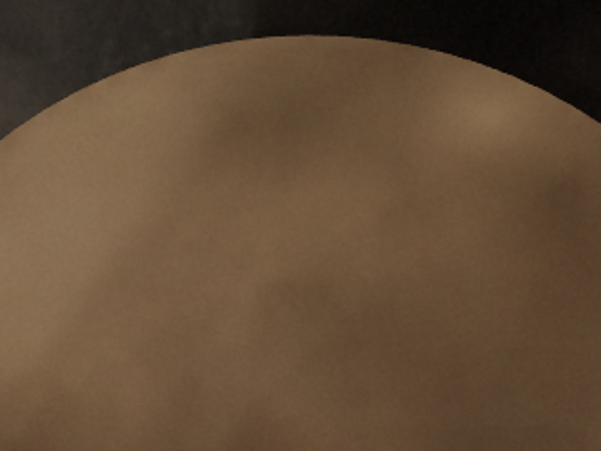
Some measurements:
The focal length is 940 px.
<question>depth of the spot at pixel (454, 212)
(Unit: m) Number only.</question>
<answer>0.104</answer>
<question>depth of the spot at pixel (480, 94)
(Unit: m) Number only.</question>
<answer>0.112</answer>
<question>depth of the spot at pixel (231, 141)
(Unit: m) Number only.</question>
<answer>0.109</answer>
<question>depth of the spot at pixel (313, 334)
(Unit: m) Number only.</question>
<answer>0.096</answer>
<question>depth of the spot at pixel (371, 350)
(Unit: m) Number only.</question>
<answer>0.095</answer>
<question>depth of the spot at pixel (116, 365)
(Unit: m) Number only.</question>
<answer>0.094</answer>
